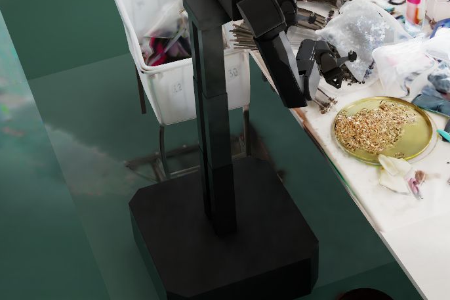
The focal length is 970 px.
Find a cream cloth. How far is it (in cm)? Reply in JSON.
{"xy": [397, 168], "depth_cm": 317.3}
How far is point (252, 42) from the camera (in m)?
3.760
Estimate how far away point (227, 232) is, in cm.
368.3
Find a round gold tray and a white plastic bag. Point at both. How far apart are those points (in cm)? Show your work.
Round gold tray: pixel (421, 138), depth: about 328.9 cm
White plastic bag: pixel (407, 55), depth: about 351.1 cm
Offset across the image: about 29.6 cm
Depth offset = 351.1 - 328.9 = 22.2 cm
Distance = sqrt(offset across the image^2 + depth offset^2) = sqrt(29.6^2 + 22.2^2) = 37.0 cm
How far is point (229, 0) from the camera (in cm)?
299.6
